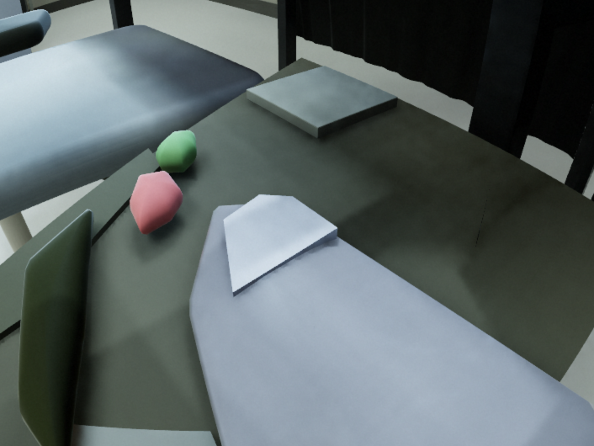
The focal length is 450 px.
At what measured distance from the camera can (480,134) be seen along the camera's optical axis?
1.391 feet

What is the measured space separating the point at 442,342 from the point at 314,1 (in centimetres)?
149.4

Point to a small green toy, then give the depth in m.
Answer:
(175, 151), 0.328 m

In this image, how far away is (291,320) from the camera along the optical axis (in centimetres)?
21.1

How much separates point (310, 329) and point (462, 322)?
0.08m

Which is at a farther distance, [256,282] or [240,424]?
[256,282]

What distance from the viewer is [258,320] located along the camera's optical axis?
21.2cm

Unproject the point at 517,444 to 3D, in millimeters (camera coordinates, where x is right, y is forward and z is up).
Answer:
(95, 160, -95)

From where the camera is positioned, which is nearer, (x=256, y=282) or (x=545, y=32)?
(x=256, y=282)

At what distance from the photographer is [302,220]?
26.5cm

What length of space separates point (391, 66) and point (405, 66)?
6.1 centimetres

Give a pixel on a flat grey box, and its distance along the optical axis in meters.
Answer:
(297, 98), 0.425 meters

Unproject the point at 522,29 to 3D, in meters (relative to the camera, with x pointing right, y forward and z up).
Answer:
(0.199, 0.337, 0.170)

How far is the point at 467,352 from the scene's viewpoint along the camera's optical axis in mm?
199

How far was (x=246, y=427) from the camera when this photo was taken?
0.17 meters

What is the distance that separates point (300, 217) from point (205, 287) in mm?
71

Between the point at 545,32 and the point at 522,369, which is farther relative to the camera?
the point at 545,32

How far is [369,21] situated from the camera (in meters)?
1.30

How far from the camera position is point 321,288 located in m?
0.23

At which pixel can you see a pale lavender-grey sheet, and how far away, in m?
[472, 438], 0.164 m
